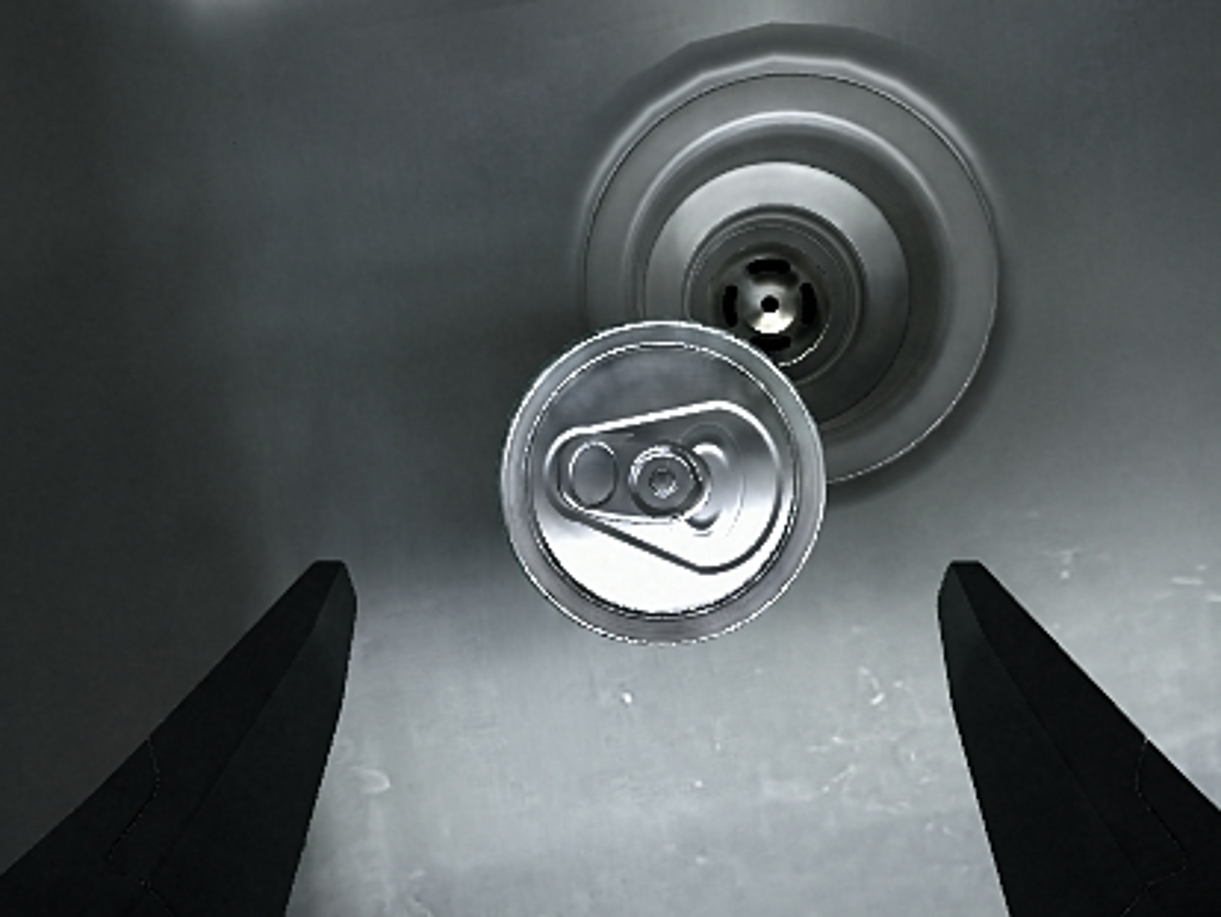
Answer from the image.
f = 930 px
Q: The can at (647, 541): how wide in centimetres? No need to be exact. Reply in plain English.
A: The true width of the can at (647, 541) is 5 centimeters.
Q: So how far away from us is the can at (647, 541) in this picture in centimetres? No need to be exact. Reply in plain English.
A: The depth at the can at (647, 541) is 15 centimeters.
